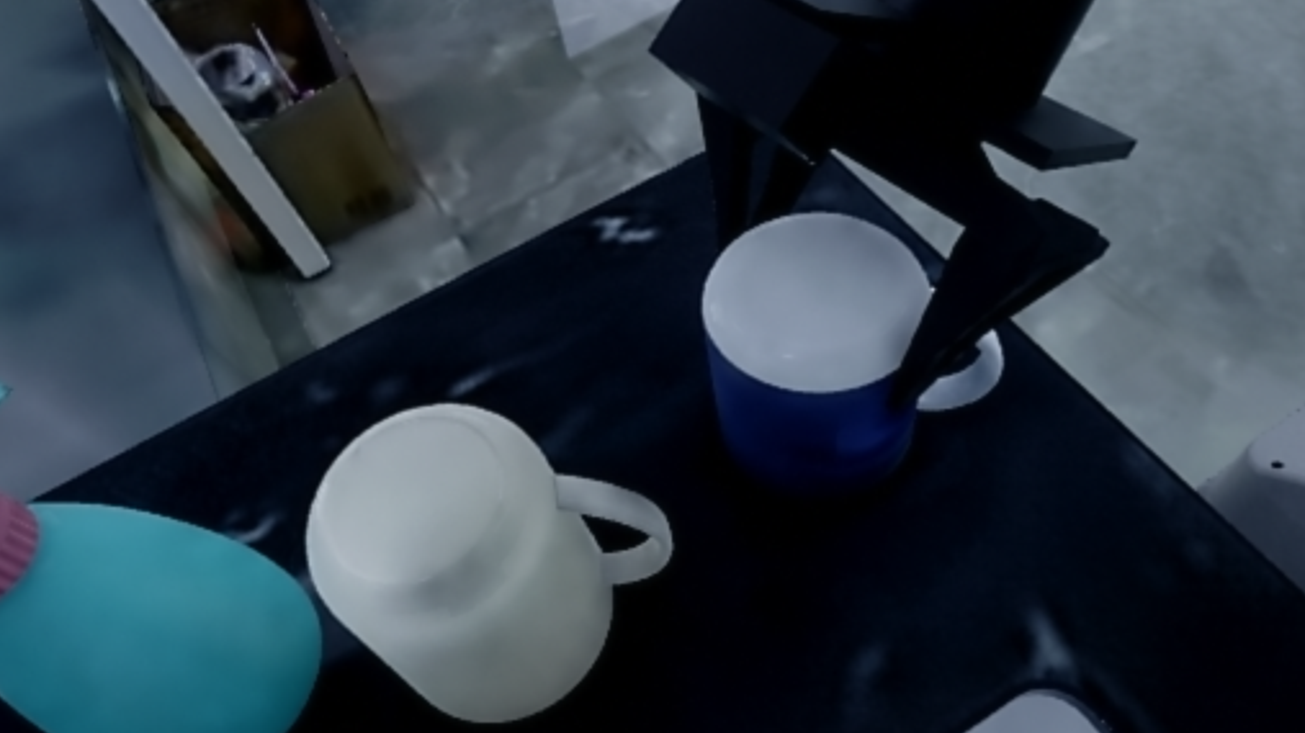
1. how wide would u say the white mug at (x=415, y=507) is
8.0 centimeters wide.
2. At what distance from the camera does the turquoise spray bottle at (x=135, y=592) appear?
Around 25.9 centimeters.
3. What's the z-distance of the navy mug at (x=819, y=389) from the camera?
27.7 centimeters.
